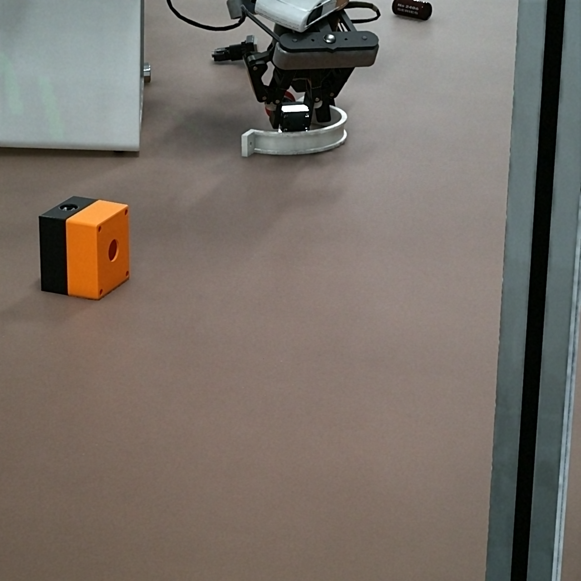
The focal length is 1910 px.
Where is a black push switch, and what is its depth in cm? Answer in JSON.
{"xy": [230, 54], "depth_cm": 271.5}
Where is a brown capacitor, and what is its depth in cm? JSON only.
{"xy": [410, 9], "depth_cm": 298.9}
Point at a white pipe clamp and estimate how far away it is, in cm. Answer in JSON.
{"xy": [292, 144], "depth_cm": 231.4}
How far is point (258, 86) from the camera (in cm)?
227.6
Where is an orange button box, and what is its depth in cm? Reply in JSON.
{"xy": [78, 259], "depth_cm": 185.1}
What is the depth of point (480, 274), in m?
1.942
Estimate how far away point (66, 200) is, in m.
1.895
